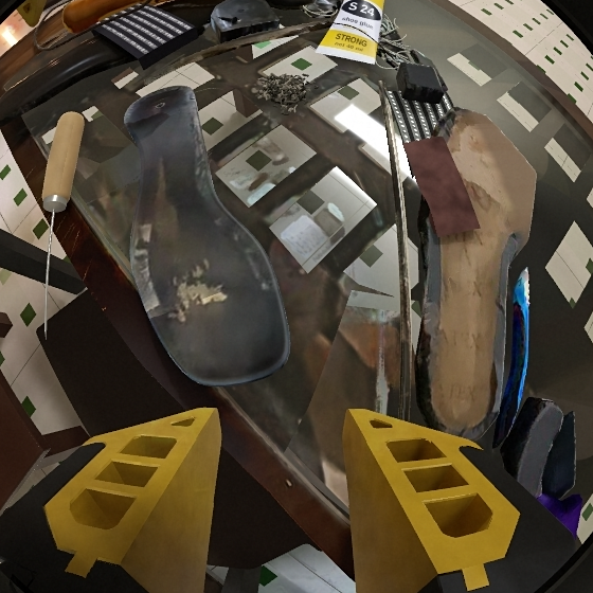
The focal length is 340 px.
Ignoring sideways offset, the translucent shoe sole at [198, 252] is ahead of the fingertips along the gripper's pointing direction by twelve centimetres.
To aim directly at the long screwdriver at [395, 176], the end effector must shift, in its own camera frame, up.
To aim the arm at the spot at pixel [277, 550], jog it zero centimetres left and thirty-five centimetres down.
